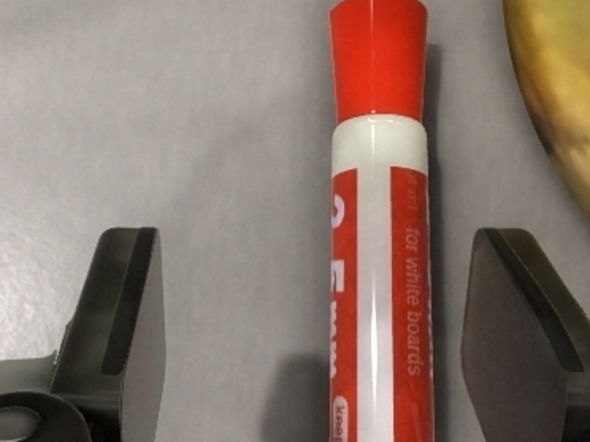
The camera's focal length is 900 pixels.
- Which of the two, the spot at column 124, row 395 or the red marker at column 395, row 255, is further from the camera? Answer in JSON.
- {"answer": "red marker at column 395, row 255"}
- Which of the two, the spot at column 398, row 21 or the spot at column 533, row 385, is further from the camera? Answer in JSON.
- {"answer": "spot at column 398, row 21"}
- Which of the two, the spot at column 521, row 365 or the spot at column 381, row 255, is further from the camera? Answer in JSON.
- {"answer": "spot at column 381, row 255"}
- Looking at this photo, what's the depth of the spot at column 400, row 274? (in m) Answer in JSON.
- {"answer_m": 0.153}
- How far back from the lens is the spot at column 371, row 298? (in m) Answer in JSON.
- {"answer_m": 0.152}
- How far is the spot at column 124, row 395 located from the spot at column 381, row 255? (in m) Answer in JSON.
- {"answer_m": 0.079}
